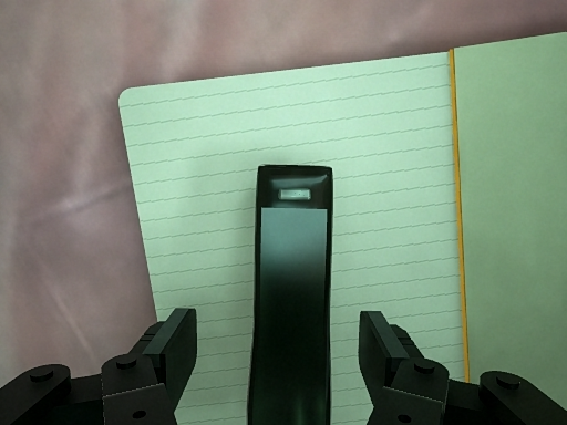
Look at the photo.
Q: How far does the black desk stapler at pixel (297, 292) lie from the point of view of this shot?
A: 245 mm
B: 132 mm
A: B
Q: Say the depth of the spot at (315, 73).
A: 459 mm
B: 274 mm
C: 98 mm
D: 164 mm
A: D
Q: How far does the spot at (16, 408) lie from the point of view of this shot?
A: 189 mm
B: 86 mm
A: B
